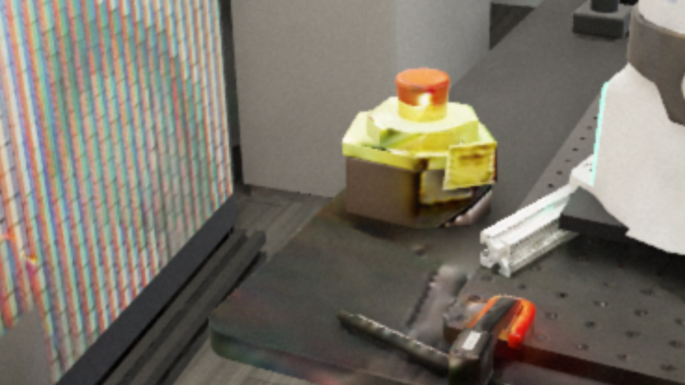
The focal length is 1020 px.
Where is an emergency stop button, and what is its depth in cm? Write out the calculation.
Location: (416, 146)
Opposite edges: (419, 68), (419, 230)
Apparent size = 230 - 68 = 162 px
Physical size ~ 12.2 cm
Distance from the camera = focal length * physical size / apparent size = 1020 * 12.2 / 162 = 76.8 cm
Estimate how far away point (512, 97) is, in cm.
102.4
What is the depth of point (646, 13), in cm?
64.0
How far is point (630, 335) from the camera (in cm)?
61.9
